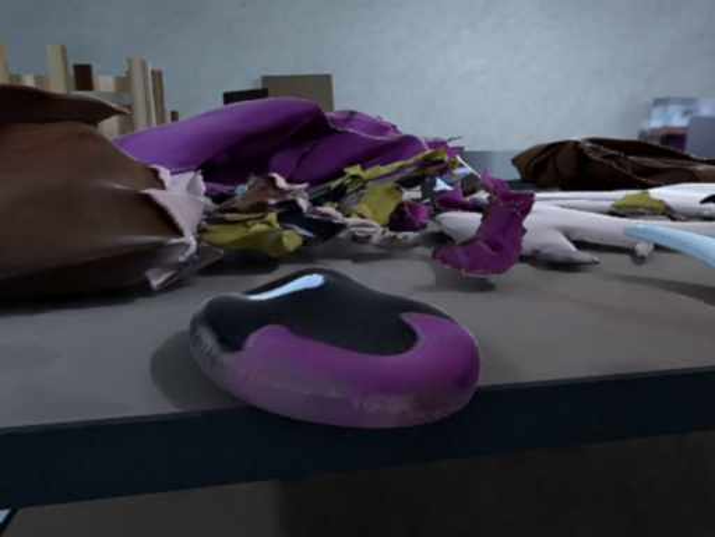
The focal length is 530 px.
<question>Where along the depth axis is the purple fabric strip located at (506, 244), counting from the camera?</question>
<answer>Approx. 439 millimetres.</answer>
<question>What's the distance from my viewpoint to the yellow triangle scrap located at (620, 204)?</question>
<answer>Approx. 808 millimetres.</answer>
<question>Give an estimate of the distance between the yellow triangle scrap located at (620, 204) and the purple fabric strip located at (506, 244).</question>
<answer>Approx. 468 millimetres.</answer>
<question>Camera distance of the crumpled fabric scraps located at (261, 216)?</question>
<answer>Approx. 508 millimetres.</answer>
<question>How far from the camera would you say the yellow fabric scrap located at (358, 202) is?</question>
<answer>Approx. 644 millimetres.</answer>
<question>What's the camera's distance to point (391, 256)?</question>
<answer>Approx. 551 millimetres.</answer>
